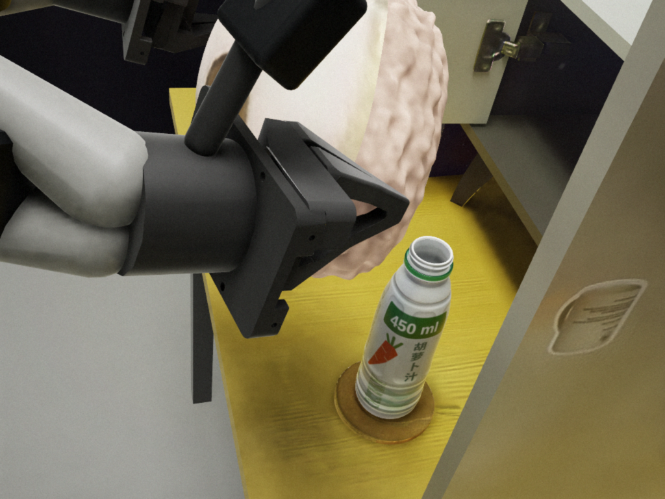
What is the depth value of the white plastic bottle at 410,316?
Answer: Estimated at 563 millimeters.
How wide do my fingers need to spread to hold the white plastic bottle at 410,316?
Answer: Roughly 60 millimeters.
